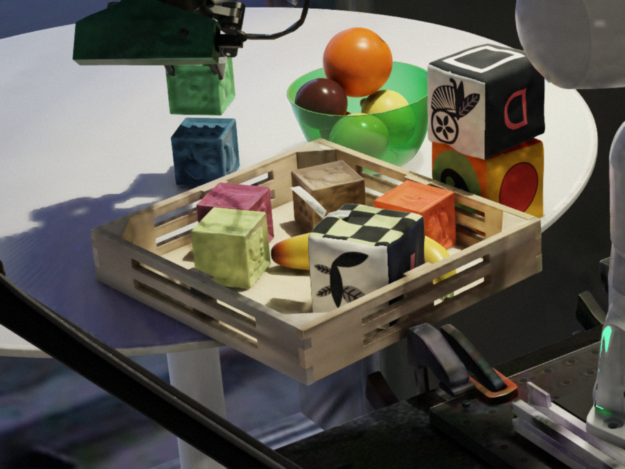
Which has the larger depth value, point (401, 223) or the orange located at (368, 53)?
The orange located at (368, 53), it's more distant.

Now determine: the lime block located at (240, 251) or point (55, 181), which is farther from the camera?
The more distant is point (55, 181).

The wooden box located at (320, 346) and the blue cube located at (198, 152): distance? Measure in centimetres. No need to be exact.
It's about 43cm.

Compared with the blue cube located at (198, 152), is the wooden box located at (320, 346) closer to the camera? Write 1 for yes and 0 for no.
1

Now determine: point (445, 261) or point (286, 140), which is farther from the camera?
Point (286, 140) is further away.

